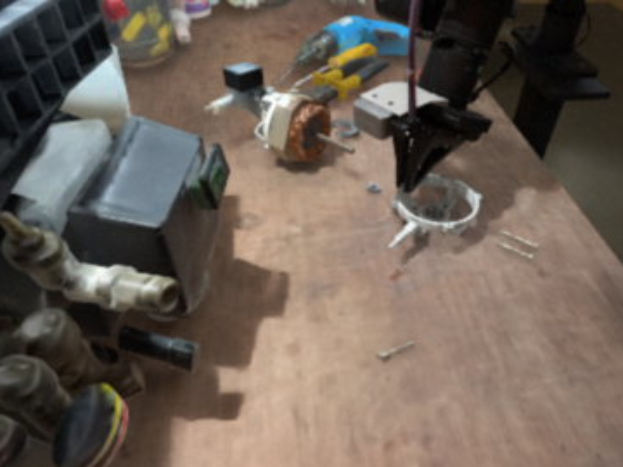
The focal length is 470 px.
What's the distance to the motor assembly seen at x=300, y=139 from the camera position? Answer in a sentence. The motor assembly seen at x=300, y=139 has a depth from the camera of 556 millimetres.
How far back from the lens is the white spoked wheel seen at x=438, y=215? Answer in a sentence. The camera is separated from the white spoked wheel seen at x=438, y=215 by 503 millimetres.
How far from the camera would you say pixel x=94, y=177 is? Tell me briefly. Pixel x=94, y=177 sits 327 millimetres from the camera.
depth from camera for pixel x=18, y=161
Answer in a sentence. The estimated depth of pixel x=18, y=161 from the camera is 282 millimetres.
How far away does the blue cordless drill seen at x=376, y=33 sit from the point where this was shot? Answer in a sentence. The z-distance from the camera to the blue cordless drill seen at x=376, y=33 is 845 millimetres.
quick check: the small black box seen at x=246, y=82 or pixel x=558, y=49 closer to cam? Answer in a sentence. For the small black box seen at x=246, y=82 versus pixel x=558, y=49, closer to the camera is the small black box seen at x=246, y=82.
